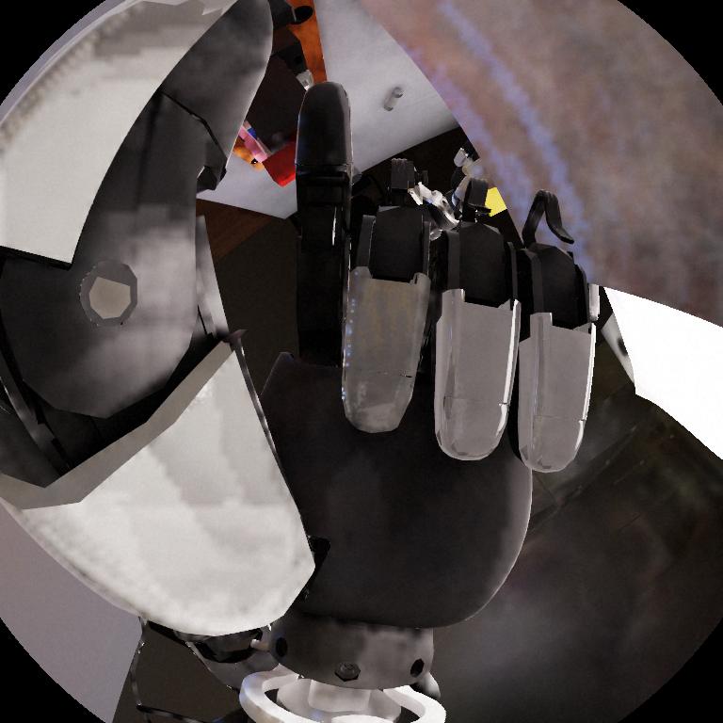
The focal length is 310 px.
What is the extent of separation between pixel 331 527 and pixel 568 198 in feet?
0.541

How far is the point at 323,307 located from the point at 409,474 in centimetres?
6.0

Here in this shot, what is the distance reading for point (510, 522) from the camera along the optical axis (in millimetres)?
68

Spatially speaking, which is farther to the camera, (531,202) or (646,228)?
(531,202)

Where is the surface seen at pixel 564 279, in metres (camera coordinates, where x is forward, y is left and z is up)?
(0.058, -0.047, 0.019)

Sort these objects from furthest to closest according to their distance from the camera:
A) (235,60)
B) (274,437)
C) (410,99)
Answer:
1. (410,99)
2. (274,437)
3. (235,60)

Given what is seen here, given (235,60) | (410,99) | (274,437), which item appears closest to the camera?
(235,60)

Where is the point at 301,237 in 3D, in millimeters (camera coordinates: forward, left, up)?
(88, 18, 38)

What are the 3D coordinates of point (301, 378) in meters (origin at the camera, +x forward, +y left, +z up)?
(0.094, 0.019, -0.005)

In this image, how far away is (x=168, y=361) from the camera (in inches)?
0.80

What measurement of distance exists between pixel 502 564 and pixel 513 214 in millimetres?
194

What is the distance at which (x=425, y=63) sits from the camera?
12.4cm

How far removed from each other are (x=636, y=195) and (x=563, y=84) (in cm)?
5.0

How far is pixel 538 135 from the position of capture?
9.7 cm

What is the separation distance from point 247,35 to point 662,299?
150 mm

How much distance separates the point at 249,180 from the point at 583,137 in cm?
43.4

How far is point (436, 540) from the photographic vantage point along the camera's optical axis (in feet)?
0.214

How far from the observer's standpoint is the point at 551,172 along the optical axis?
108mm

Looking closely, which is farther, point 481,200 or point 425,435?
point 425,435

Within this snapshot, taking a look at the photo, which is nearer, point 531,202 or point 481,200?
point 481,200

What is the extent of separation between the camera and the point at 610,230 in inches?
3.65

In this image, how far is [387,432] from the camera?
0.277 feet

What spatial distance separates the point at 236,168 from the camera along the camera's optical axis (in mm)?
315
